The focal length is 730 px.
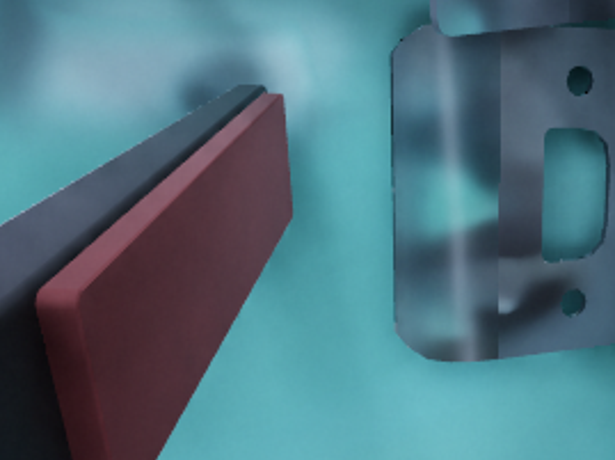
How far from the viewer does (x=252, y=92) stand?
0.117 metres

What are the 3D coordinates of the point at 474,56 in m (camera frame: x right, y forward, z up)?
(0.028, 0.122, 0.029)

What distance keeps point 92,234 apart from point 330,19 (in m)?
0.073

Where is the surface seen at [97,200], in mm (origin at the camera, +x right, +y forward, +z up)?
(-19, 74, 3)

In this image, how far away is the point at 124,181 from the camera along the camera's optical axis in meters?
0.079

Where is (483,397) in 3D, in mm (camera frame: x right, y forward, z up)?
(34, 139, -33)

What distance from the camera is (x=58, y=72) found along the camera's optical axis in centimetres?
12.8

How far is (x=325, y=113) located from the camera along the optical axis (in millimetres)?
130

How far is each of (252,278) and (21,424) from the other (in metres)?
0.049

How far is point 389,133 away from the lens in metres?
0.130

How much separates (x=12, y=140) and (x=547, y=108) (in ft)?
0.287

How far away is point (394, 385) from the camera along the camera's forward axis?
0.452ft

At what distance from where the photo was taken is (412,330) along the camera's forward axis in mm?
132

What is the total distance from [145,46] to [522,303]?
77mm

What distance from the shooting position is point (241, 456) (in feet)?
0.457

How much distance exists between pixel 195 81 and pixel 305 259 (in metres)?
0.035

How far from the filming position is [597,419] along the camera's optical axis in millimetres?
140
